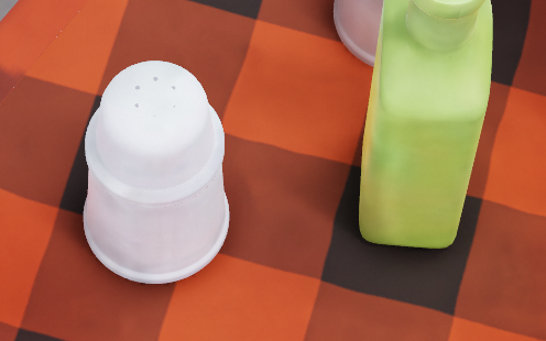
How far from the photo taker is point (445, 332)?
65.9 cm

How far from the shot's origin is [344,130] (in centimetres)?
69.0

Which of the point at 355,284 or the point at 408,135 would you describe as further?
the point at 355,284

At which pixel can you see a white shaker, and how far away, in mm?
[159,179], 616 mm

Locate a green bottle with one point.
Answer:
(451,29)

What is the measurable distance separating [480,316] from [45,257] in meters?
0.128

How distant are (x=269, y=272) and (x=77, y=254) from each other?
0.056 meters

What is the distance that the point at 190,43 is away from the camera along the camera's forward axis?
2.303 feet

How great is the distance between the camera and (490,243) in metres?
0.673

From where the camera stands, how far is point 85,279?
0.663 m

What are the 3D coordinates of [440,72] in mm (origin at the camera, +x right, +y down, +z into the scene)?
(44, -26, 597)

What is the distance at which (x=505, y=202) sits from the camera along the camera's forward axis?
2.231ft

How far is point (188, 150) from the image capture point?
2.003 ft

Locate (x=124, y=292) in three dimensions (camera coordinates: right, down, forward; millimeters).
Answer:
(-43, 35, 661)

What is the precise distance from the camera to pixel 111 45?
701mm

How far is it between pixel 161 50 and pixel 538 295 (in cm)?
13.9

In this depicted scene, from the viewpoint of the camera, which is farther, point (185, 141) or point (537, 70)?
point (537, 70)

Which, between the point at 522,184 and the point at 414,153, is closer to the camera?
the point at 414,153

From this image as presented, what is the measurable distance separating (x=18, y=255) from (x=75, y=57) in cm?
6.9
